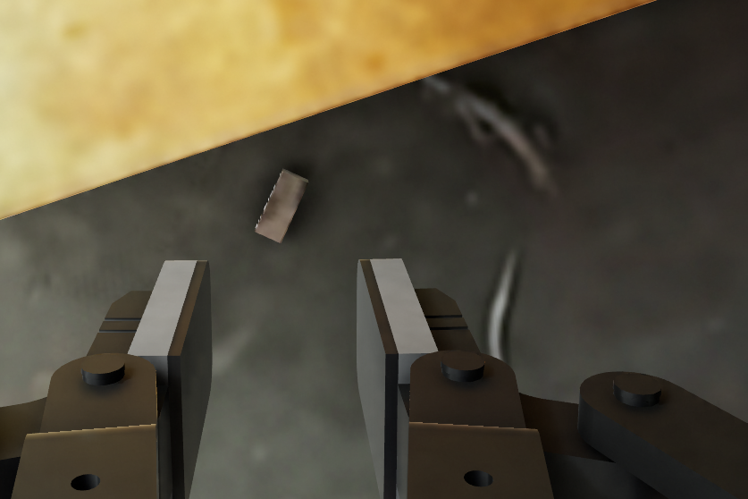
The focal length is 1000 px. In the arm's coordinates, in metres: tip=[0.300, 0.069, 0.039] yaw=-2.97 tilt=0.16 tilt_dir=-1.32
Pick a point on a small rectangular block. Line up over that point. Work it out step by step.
Small rectangular block: at (277, 224)
Spot straight below the gripper: (287, 260)
Gap right in the image ≈ -0.002 m
Gap up in the image ≈ 0.010 m
Image right, in the arm's axes = (cos(yaw), sin(yaw)) = (cos(-2.97), sin(-2.97)) = (-0.985, -0.171)
Image up, in the arm's axes = (-sin(yaw), cos(yaw)) = (0.171, -0.985)
Move = gap right × image right + gap up × image up = -0.002 × (-0.985, -0.171) + 0.010 × (0.171, -0.985) = (0.004, -0.010) m
New position = tip + move = (0.300, 0.069) + (0.004, -0.010) = (0.304, 0.059) m
Length of the move = √(0.004² + (-0.010)²) = 0.011 m
Lined up before moving (within 0.02 m)? 0.011 < 0.02, so yes
